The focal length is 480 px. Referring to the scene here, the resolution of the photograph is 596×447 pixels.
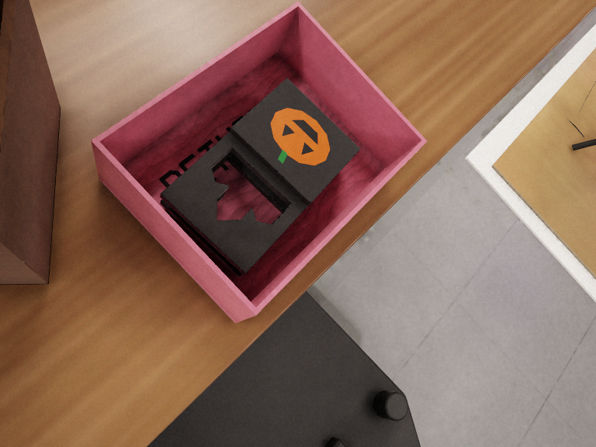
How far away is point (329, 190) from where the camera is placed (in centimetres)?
33.0

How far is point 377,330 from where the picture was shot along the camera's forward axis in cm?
129.9

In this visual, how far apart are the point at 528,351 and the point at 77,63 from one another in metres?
1.48

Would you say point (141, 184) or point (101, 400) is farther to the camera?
point (141, 184)

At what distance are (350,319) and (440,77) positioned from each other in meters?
0.96

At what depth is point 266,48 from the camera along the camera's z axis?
0.32 m

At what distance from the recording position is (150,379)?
0.27m

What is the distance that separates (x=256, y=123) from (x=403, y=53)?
0.17 meters

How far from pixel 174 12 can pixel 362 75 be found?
141 millimetres

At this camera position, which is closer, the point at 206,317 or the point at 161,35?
the point at 206,317

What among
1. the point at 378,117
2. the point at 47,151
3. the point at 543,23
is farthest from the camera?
the point at 543,23

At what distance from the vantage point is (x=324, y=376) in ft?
3.08

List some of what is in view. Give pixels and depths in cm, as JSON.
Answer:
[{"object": "dark grey block", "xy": [295, 165], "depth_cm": 28.6}]

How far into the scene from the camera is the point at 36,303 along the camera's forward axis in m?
0.26

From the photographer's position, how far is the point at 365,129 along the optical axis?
33.6 centimetres

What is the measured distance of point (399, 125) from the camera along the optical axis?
1.015 feet

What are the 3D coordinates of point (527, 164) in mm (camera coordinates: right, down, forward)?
(762, -195, 1602)

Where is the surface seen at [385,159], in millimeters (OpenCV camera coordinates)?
(62, -45, 342)
